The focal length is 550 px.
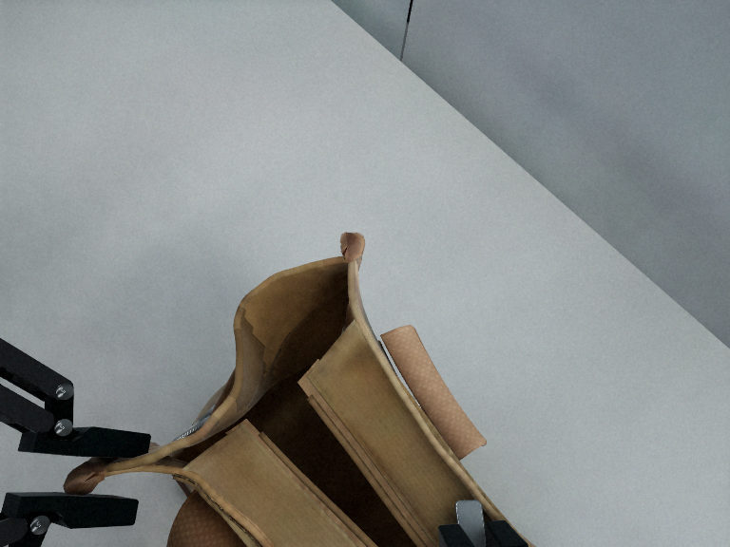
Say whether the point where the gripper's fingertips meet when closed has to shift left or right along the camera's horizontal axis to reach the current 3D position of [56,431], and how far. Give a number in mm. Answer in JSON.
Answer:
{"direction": "left", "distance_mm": 123}

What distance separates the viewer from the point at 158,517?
0.347 metres

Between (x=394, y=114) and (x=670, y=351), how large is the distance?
0.288m

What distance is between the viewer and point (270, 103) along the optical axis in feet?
1.507

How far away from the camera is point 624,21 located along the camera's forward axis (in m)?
0.339

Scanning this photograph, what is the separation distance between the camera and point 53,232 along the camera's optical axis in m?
0.406

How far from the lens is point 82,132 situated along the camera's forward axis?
43.7 centimetres

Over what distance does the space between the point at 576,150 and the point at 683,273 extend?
0.128 meters

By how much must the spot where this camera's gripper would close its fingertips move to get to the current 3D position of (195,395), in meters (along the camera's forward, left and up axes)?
(0.195, 0.152, 0.007)

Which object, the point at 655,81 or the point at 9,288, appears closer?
the point at 655,81

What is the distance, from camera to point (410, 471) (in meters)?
0.198

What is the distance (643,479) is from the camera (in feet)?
1.239

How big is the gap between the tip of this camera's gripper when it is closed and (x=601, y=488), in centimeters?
23.8

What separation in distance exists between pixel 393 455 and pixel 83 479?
0.333ft

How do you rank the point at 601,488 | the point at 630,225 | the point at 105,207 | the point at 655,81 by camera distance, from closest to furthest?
the point at 655,81, the point at 601,488, the point at 105,207, the point at 630,225

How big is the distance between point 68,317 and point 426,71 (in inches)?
15.01

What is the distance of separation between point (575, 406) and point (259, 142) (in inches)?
12.45

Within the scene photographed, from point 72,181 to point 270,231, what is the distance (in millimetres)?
158

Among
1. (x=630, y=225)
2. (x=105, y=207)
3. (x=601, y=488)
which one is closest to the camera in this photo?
(x=601, y=488)

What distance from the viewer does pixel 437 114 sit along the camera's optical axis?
46.9 centimetres

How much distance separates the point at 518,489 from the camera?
0.369 meters

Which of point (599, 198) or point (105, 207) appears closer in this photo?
point (105, 207)

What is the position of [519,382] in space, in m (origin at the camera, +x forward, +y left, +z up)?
(0.394, -0.112, -0.079)

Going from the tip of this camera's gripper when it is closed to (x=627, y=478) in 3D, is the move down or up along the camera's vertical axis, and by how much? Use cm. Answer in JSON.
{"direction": "down", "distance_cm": 5.0}

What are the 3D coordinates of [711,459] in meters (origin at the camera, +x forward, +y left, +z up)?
(0.386, -0.245, -0.131)

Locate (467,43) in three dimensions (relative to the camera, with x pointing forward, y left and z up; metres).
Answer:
(0.461, -0.086, 0.195)
